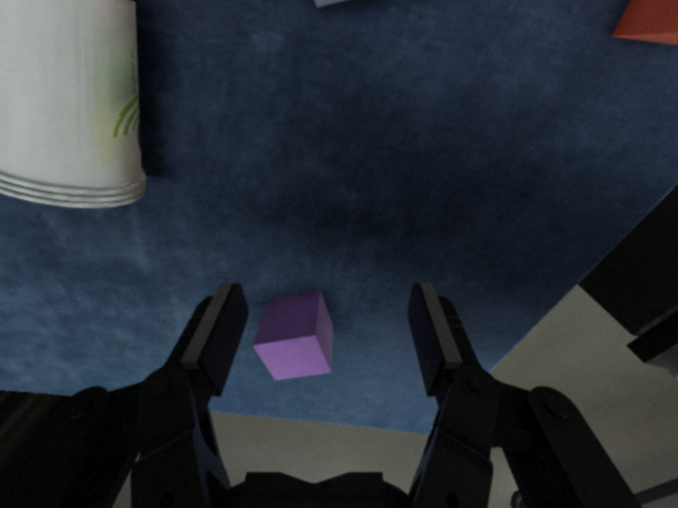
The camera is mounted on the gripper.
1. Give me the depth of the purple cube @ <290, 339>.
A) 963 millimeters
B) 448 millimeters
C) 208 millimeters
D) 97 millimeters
C
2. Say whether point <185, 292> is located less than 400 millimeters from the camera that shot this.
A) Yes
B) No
A
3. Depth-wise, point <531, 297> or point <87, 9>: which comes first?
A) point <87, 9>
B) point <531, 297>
A
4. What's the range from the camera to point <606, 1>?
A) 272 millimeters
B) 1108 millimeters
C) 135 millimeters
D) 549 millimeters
C
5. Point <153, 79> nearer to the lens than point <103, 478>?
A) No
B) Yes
A
